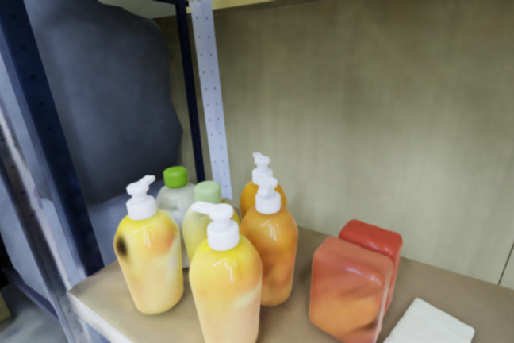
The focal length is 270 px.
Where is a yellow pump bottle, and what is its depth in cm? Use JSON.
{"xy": [153, 228], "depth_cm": 36.2}
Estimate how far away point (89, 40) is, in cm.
46.0
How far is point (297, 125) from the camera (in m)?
0.586
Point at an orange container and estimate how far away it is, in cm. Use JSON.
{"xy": [350, 315], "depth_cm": 33.3}
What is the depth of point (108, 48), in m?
0.490
